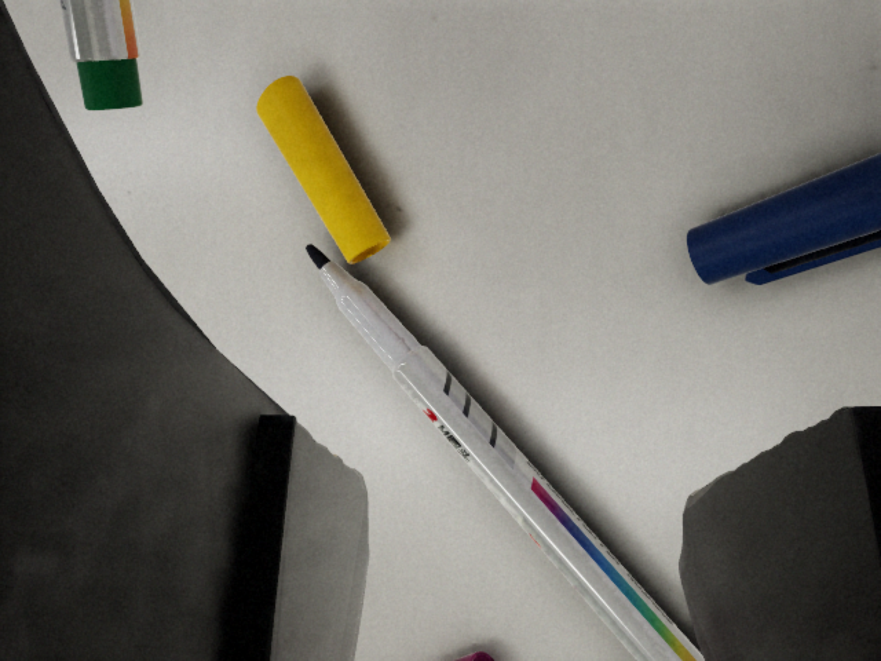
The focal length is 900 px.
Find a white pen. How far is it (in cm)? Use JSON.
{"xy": [459, 423], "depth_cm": 19.1}
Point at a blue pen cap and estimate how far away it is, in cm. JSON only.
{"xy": [759, 232], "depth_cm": 15.1}
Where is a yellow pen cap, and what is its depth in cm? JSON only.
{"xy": [289, 95], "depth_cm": 19.3}
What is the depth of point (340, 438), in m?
0.223
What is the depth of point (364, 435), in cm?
21.9
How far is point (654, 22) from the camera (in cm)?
16.2
